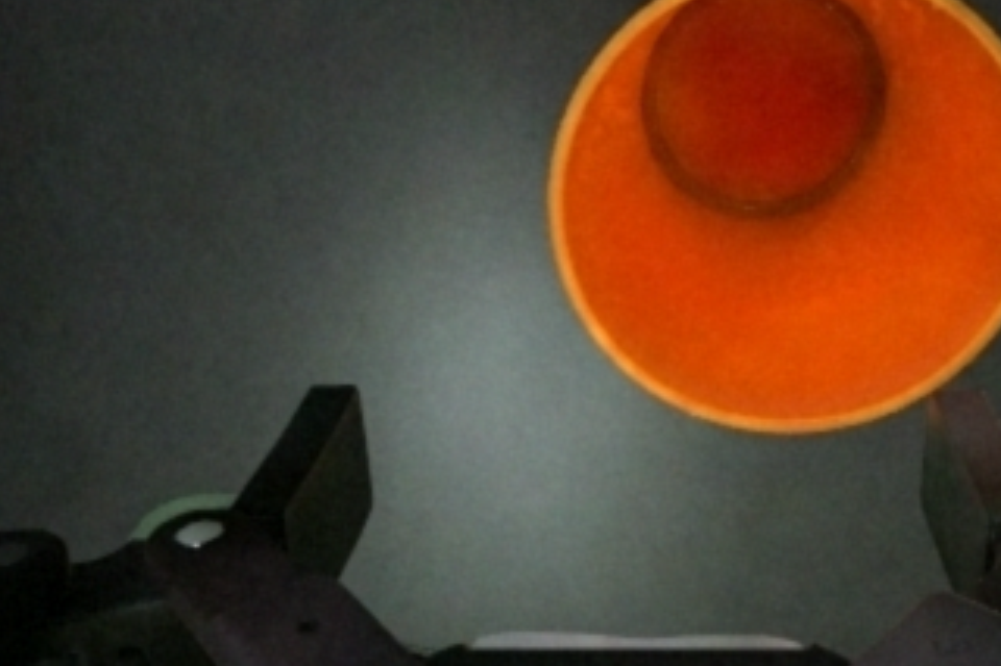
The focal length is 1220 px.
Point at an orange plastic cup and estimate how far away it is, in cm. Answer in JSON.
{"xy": [786, 254], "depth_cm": 25.4}
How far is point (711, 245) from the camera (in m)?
0.253
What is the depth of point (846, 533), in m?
0.311
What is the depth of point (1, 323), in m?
0.287
